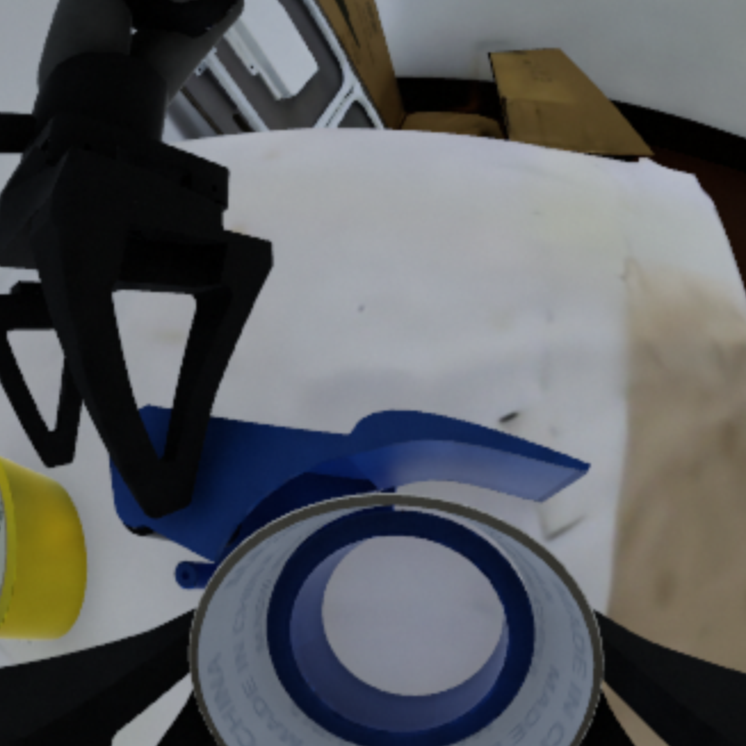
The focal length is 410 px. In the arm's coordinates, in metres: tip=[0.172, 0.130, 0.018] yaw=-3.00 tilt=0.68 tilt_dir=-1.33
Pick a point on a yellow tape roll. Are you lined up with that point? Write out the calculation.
Yellow tape roll: at (21, 528)
Where the gripper would land if it went straight down: (413, 599)
Error right in the image ≈ -0.164 m
Error up in the image ≈ 0.000 m
Image right, in the arm's axes = (cos(yaw), sin(yaw)) = (cos(-3.00), sin(-3.00)) = (-0.990, -0.141)
Image up, in the arm's axes = (-sin(yaw), cos(yaw)) = (0.141, -0.990)
Move = error right × image right + error up × image up = -0.164 × (-0.990, -0.141) + 0.000 × (0.141, -0.990) = (0.162, 0.023) m
Goal = tip + move = (0.172, 0.130) + (0.162, 0.023) = (0.334, 0.153) m
Length of the move = √(0.162² + 0.023²) = 0.164 m
Lined up (within 0.02 m)? 0.164 ≥ 0.02, so no
